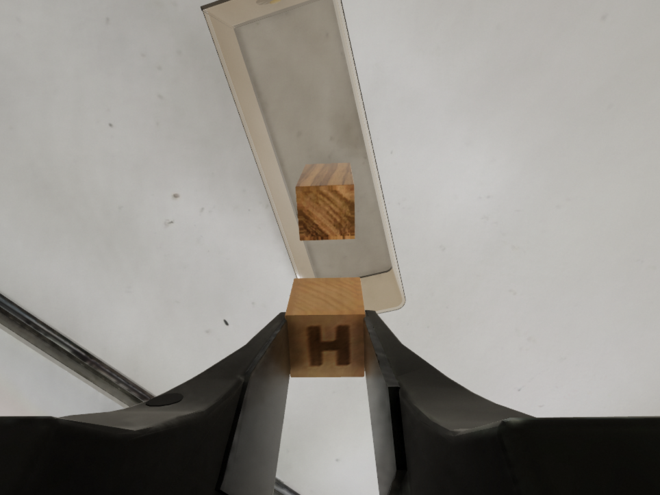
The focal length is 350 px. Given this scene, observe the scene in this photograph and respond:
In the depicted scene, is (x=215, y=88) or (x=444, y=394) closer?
(x=444, y=394)

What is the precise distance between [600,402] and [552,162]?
0.952 ft

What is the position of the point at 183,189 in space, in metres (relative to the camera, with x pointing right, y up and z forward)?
(-0.125, 0.050, 0.297)

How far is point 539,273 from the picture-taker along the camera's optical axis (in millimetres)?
323

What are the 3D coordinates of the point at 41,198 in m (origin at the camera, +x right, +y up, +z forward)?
(-0.252, 0.043, 0.303)

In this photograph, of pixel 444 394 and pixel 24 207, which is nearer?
pixel 444 394

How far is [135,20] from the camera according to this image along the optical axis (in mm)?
248

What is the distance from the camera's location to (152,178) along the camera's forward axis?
294 millimetres

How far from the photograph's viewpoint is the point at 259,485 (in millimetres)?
93

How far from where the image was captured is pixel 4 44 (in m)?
0.255

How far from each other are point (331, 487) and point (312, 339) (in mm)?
432

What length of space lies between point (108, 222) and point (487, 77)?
1.103ft

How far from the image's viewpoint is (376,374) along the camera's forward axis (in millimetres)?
93

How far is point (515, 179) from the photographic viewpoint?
0.288 metres

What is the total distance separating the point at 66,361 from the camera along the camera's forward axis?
38.9 centimetres

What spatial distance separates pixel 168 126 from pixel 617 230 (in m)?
0.390

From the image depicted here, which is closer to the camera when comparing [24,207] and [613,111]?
[613,111]
